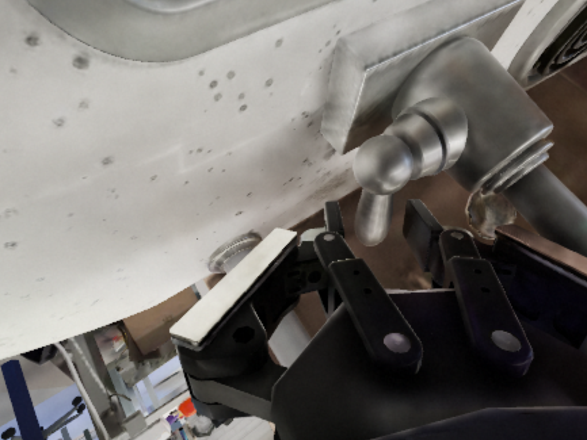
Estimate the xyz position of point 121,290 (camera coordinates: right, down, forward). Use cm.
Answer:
(-9.7, 4.1, 18.0)

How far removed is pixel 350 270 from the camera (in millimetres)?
96

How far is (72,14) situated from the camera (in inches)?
2.57

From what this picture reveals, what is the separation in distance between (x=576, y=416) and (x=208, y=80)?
0.361 ft

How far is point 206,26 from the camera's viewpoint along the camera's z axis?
0.267 feet

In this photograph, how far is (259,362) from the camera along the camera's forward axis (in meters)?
0.079

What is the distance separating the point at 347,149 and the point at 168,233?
0.323 feet

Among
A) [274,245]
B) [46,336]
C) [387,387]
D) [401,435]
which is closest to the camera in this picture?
[401,435]

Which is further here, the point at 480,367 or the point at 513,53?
the point at 513,53

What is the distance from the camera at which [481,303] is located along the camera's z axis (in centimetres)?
8.0

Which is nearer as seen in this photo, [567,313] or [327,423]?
[327,423]

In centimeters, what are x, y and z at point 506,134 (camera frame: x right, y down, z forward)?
(7.8, -3.1, 11.1)

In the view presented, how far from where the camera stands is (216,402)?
0.084m

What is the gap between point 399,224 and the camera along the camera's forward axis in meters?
0.262

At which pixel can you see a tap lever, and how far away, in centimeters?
(395,168), 11.5 centimeters

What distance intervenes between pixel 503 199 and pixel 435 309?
16.6 centimetres

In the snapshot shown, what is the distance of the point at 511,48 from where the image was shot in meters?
0.211

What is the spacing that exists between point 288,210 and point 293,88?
11.0cm
